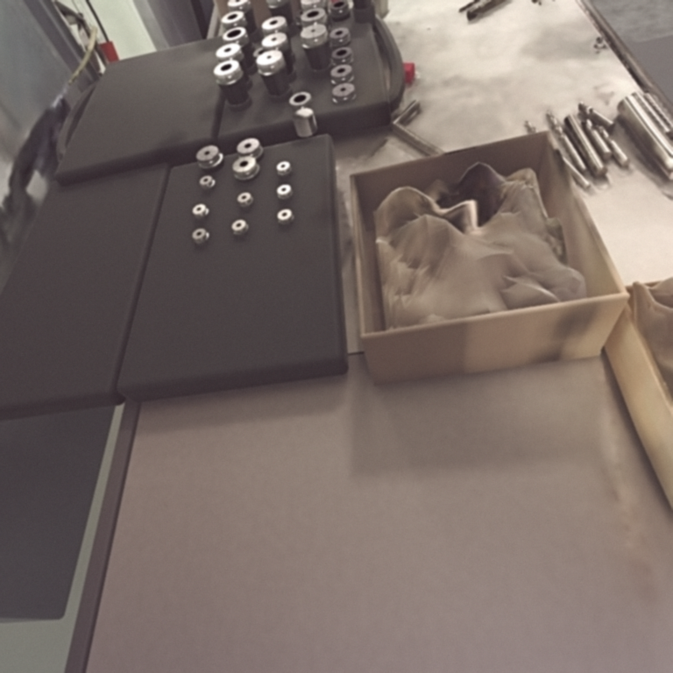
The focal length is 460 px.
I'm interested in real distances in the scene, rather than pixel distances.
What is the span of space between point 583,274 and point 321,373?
0.639 ft

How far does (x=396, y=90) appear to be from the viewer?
0.486 meters

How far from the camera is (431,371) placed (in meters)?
0.323

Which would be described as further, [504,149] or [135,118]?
[135,118]

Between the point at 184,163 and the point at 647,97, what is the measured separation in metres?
0.473

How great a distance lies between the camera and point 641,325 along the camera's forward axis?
263 millimetres

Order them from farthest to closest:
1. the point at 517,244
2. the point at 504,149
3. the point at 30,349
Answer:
the point at 30,349
the point at 504,149
the point at 517,244

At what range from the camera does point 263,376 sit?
0.338 m

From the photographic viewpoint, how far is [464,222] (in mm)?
332

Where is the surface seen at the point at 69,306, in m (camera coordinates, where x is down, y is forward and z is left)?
(-0.027, 0.414, 0.242)

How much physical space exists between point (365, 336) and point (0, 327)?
353 mm

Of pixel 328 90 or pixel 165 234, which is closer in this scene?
pixel 165 234

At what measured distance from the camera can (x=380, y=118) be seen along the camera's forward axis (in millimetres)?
479

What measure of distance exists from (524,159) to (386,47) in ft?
0.930

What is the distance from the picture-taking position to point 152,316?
381 mm

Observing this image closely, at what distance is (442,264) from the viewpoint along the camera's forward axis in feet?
1.030

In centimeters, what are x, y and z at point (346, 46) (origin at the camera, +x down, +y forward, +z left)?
(-34.7, 54.7, -1.2)
